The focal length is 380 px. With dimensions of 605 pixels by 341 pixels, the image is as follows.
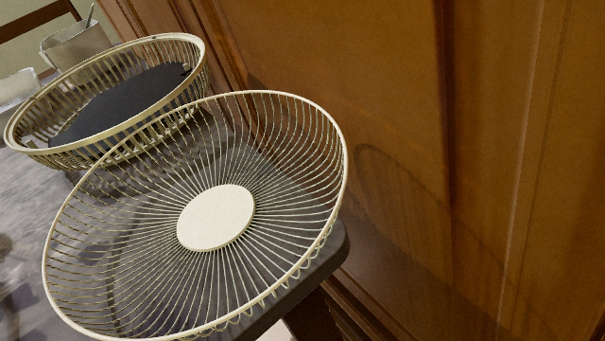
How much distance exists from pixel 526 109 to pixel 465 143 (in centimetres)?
5.8

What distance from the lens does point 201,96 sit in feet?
1.44

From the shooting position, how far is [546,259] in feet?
0.82

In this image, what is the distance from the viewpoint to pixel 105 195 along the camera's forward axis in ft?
1.32

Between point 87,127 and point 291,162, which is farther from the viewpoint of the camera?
point 291,162

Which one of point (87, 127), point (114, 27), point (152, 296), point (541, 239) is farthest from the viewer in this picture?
point (114, 27)

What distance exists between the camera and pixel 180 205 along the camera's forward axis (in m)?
0.35

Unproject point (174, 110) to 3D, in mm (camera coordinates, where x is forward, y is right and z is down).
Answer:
(385, -128, -60)

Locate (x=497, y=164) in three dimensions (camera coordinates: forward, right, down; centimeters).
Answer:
(24.7, 12.5, -0.4)

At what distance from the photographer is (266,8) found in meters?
0.37

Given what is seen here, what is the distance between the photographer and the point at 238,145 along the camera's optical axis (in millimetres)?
402

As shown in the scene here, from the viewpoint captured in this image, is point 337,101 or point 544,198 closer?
point 544,198

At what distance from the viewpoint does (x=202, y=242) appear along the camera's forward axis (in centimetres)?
30.9

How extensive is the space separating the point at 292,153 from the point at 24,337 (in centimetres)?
37.1

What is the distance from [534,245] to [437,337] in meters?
0.32

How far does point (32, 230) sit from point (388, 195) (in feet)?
1.20

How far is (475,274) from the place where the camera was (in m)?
0.35

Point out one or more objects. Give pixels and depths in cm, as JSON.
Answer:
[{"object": "cream wire fan guard", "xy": [200, 229], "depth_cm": 31.9}]
